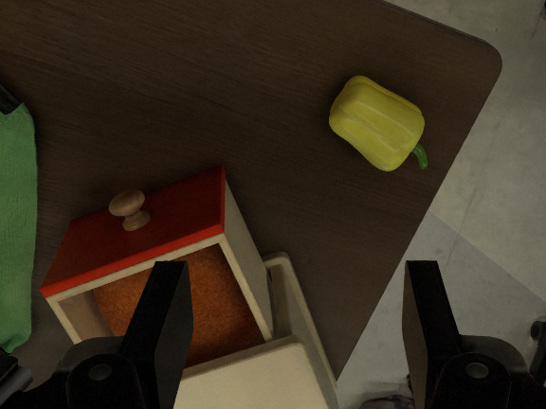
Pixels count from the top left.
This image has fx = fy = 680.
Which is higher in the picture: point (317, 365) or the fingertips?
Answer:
The fingertips
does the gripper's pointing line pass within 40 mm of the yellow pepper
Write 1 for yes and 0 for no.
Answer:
0
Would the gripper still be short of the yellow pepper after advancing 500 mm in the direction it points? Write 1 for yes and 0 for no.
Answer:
0
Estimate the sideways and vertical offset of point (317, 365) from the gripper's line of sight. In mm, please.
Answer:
Right by 6 mm, down by 238 mm
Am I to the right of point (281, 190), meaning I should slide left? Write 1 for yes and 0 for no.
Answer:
1
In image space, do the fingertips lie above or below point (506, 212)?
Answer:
Below
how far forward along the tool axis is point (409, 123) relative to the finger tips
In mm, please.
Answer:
264 mm
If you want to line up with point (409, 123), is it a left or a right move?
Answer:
Right
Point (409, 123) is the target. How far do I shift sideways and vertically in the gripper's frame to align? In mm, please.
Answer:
Right by 64 mm, down by 51 mm
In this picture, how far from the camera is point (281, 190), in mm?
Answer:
486 mm
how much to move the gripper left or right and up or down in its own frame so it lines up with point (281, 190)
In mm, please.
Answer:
Left by 20 mm, down by 113 mm
